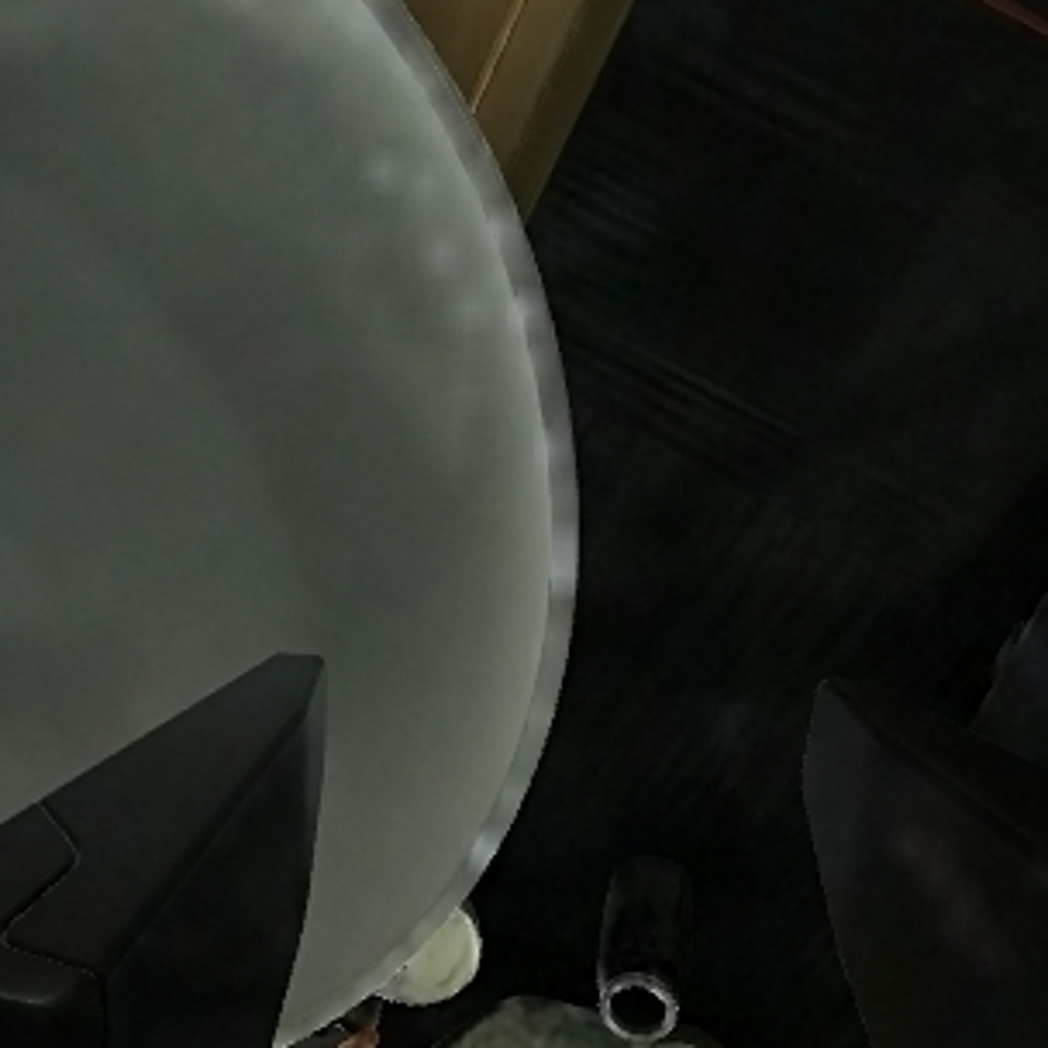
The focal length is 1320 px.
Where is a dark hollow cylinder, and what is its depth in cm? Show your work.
Position in the image: (649, 980)
Endpoints: (600, 942), (688, 952)
Size in the image = √((688 − 600)² + (952 − 942)²) = 89 px
Real size ≈ 7.1 cm
Distance from the camera = focal length × real size ÷ size in the image = 1320 × 7.1 ÷ 89 = 105.3 cm
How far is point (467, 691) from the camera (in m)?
0.173
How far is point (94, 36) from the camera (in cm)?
18.5
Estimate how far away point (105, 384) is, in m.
0.208
